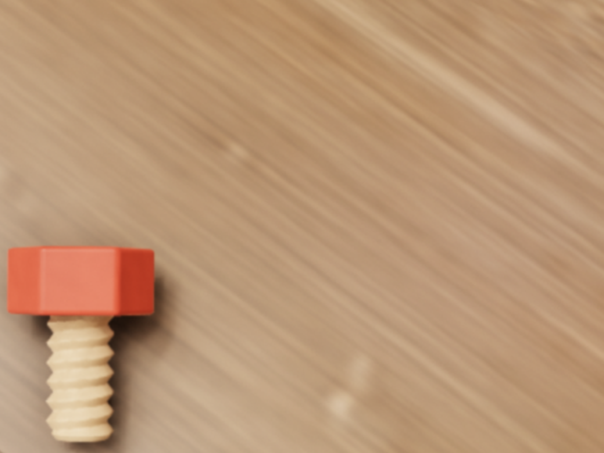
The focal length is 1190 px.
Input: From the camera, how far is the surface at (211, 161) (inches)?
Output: 9.5 inches
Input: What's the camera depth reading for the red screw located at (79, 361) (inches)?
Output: 8.3 inches
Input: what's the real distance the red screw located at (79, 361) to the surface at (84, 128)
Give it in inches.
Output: 2.1 inches
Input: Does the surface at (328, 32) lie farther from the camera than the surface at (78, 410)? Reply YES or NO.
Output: YES
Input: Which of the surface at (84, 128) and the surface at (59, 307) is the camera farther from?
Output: the surface at (84, 128)
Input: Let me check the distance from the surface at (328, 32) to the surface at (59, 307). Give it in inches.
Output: 3.5 inches
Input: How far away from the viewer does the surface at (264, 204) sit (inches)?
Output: 9.5 inches
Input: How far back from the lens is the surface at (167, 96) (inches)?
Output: 9.6 inches
